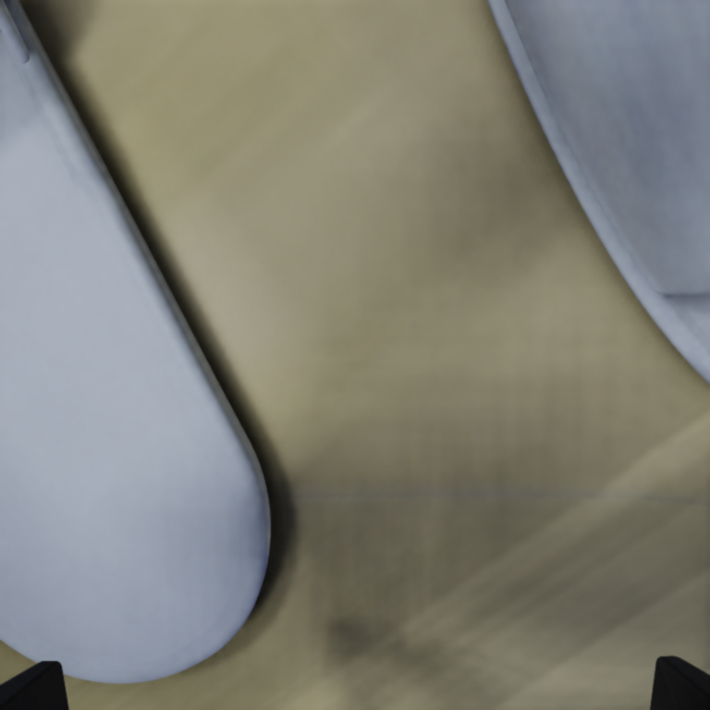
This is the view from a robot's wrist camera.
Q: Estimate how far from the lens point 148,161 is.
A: 0.158m
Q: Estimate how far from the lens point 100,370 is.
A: 0.155m
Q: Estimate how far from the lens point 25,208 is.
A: 0.151m
